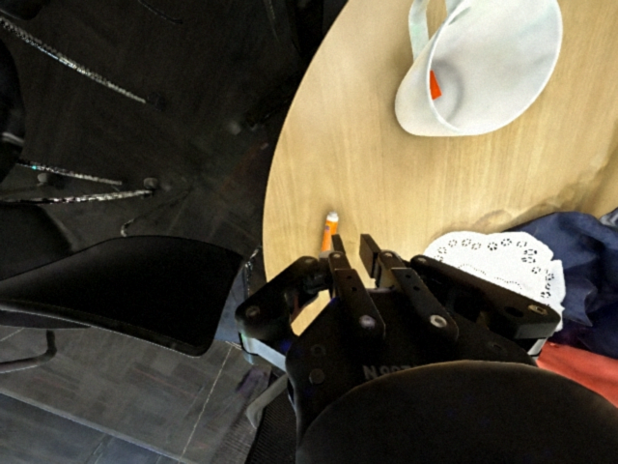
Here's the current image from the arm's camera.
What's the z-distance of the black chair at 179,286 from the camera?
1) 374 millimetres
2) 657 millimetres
1
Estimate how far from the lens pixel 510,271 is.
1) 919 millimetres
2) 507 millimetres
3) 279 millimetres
3
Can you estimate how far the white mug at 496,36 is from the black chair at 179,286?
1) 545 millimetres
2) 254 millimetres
1
